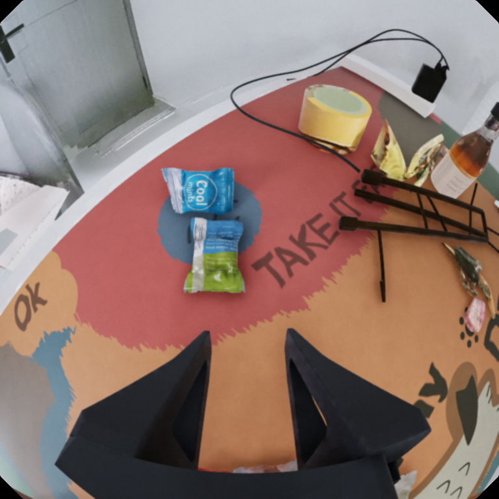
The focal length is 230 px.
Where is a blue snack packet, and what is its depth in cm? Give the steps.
Position in the image: (210, 188)
Edge pixels: (197, 171), (197, 211)
Size in pixels = 211 - 171 = 40 px
Physical size: about 3.3 cm
Distance from the camera = focal length * physical size / size in pixels = 230 * 3.3 / 40 = 19.0 cm
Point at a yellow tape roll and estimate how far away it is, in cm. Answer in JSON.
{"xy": [347, 123], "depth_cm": 19.2}
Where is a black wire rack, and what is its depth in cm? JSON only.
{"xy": [346, 221], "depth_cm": 17.5}
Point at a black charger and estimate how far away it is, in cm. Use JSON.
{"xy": [433, 84], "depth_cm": 24.0}
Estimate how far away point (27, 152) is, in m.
0.390
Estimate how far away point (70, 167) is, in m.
0.510
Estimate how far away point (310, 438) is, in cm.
6.9
